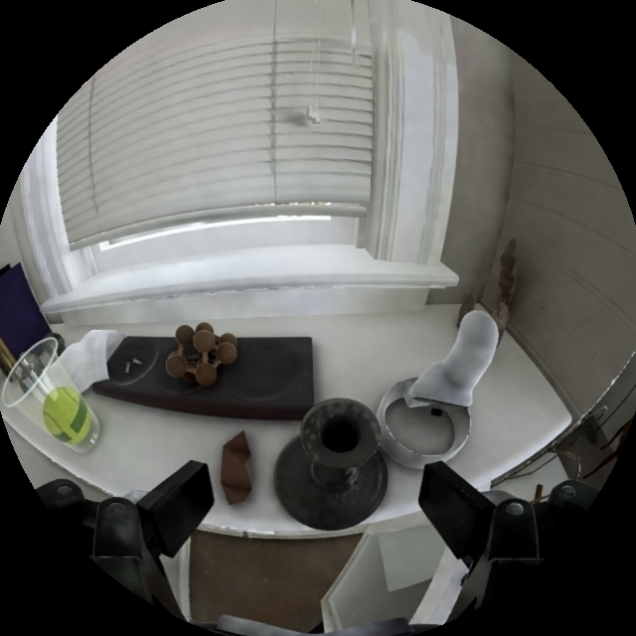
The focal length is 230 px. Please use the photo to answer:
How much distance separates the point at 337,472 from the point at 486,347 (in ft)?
0.421

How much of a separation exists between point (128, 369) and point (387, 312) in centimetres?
39.8

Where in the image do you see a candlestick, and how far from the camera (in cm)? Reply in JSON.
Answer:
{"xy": [328, 451], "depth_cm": 10.0}

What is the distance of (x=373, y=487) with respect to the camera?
0.142 metres

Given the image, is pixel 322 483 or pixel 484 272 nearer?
pixel 322 483

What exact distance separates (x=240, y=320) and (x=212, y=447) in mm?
202

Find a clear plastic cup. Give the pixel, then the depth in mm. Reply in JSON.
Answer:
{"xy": [79, 414], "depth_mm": 124}

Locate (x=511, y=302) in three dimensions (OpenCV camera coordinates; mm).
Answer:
(337, -27, 298)

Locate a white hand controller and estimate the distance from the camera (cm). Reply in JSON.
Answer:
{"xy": [448, 378], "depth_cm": 16.1}

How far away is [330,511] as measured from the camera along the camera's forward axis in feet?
0.414

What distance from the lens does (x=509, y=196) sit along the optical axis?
25.8 cm

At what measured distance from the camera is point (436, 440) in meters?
0.177

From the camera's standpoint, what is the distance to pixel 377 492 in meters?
0.139

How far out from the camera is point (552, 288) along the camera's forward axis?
206 mm

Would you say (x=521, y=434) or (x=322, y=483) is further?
(x=521, y=434)

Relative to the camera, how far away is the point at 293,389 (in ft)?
0.711

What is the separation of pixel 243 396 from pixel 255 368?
0.152 ft

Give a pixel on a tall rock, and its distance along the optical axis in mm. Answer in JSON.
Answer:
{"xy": [506, 293], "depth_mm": 272}

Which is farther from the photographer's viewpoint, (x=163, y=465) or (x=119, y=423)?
(x=119, y=423)

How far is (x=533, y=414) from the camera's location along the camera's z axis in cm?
17.5

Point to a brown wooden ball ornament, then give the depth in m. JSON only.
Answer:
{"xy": [203, 371], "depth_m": 0.204}

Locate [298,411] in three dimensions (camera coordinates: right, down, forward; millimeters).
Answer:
(-18, 87, 198)
